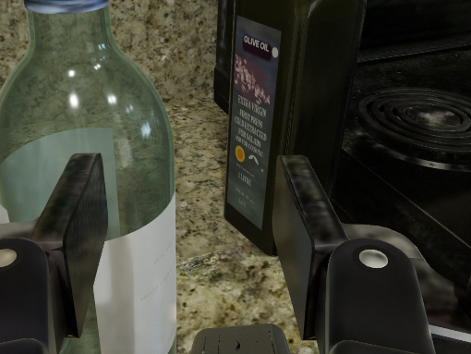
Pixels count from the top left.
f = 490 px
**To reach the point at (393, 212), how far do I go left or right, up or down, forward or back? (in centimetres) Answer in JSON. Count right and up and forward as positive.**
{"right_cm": 16.1, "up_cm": -15.0, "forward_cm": 22.4}

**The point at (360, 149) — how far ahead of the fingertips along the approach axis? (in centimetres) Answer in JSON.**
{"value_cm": 33.1}

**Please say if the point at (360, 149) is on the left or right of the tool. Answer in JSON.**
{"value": "right"}

